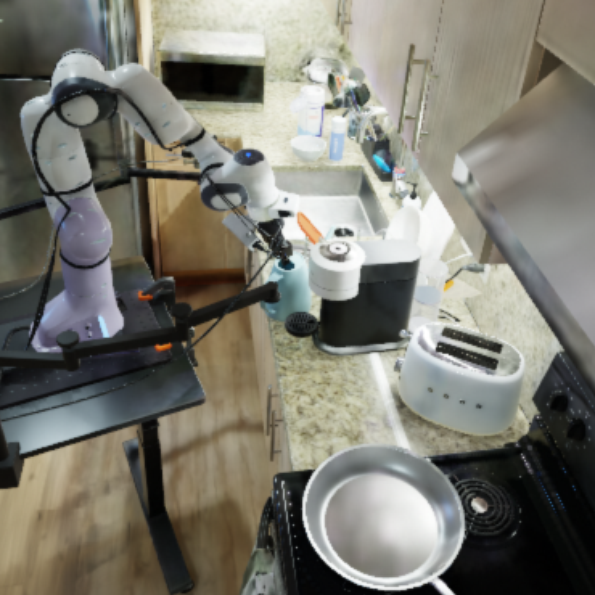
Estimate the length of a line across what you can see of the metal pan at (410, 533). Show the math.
True span: about 26.2 cm
Endpoints: (386, 590), (443, 473)
Span in pixels = sqrt((443 - 386)^2 + (590 - 473)^2) = 130 px
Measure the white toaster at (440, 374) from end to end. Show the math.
True span: about 31.4 cm
Endpoints: (395, 363), (520, 394)
Span in pixels = sqrt((520 - 395)^2 + (394 - 363)^2) = 129 px
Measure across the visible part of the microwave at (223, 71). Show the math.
True span: about 46.2 cm
Endpoints: (157, 67), (265, 74)
Span in pixels = sqrt((265 - 157)^2 + (74 - 67)^2) = 108 px
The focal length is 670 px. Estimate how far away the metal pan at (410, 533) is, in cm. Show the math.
Distance = focal length * true span / span in pixels = 670 * 26.2 / 130 = 135.0 cm
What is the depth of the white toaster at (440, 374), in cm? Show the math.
Distance = focal length * true span / span in pixels = 670 * 31.4 / 129 = 163.1 cm
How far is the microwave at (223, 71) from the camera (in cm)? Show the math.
Distance = focal length * true span / span in pixels = 670 * 46.2 / 108 = 286.6 cm
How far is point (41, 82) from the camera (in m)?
2.400
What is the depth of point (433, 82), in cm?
141.4
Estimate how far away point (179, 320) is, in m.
1.312
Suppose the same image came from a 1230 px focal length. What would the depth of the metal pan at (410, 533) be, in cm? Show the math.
Distance = focal length * true span / span in pixels = 1230 * 26.2 / 130 = 247.9 cm
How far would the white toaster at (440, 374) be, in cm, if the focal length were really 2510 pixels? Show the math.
Distance = focal length * true span / span in pixels = 2510 * 31.4 / 129 = 611.0 cm
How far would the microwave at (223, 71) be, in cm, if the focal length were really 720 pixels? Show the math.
Distance = focal length * true span / span in pixels = 720 * 46.2 / 108 = 308.0 cm
